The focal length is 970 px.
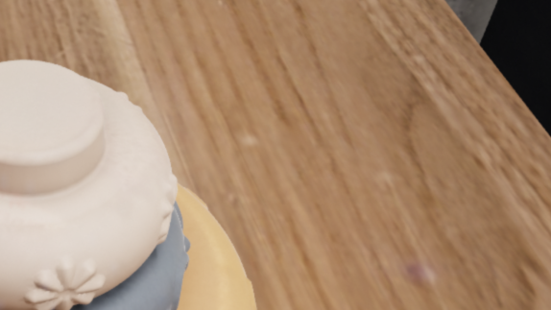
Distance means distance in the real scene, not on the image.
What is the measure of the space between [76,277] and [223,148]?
0.341 ft

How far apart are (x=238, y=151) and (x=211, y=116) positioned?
0.047 feet

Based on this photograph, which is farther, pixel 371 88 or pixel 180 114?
pixel 371 88

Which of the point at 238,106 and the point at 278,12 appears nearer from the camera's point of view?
the point at 238,106

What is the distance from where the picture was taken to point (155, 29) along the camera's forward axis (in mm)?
283

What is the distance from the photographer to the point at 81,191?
0.155 m

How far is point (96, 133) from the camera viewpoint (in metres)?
0.155

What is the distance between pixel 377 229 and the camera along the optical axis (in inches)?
9.42

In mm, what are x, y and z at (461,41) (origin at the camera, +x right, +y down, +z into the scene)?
(57, -35, 306)

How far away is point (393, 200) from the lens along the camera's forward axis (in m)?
0.248

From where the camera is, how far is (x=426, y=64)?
294mm

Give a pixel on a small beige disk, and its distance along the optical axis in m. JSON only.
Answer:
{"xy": [45, 176], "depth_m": 0.150}

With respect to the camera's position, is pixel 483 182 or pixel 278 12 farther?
pixel 278 12

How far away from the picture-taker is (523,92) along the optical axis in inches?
26.37

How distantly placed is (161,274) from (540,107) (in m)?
0.523

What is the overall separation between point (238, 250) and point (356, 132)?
57 mm

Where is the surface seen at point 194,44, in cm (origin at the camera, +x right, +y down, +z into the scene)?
(-2.4, -3.2, 28.1)

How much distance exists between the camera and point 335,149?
25.8 centimetres
